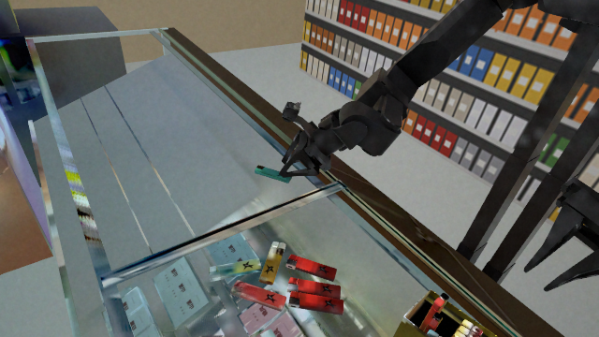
Could you tell me how far apart the red lighter at [329, 276] and the teal lighter at [260, 170] really are, in inches? Roughly is fine. -> 11 inches
the depth at the red lighter at [329, 276], in inches? Roughly is fine. -> 21 inches
I want the one farther from the camera, the teal lighter at [260, 170] or the yellow lighter at [273, 268]. -> the teal lighter
In this image, is point [315, 163] over 17 inches away from the camera? (yes/no) -> yes
please estimate depth for point [359, 136]
(Unit: inches) Roughly is fine. -> 25 inches
What's the spatial distance between point [359, 136] and the yellow lighter at [273, 268], in inches? Roughly is fine. -> 11 inches
Range to point [243, 293], in inches? Roughly is fine. -> 20 inches
Let me know the depth of point [210, 269]. (Unit: inches) Roughly is fine. -> 21 inches
